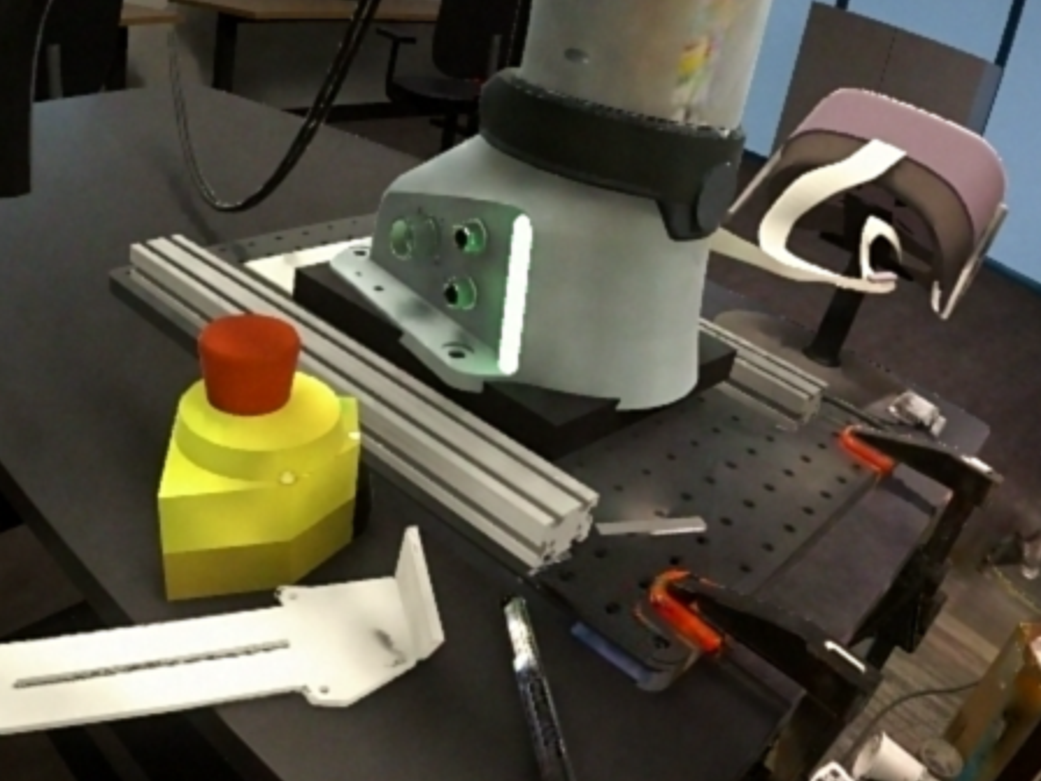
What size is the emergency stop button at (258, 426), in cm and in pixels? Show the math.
Real span ~ 11.2 cm
Edges: (247, 313), (274, 587)
Span in the image = sqrt((274 - 247)**2 + (587 - 313)**2) = 275 px
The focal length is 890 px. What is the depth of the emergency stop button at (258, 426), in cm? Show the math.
Depth = focal length * real span / span in the image = 890 * 11.2 / 275 = 36.2 cm
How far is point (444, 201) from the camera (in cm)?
42.6
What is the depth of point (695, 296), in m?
0.428
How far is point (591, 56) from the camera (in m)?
0.344
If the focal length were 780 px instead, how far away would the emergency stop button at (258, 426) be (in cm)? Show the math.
Depth = focal length * real span / span in the image = 780 * 11.2 / 275 = 31.8 cm
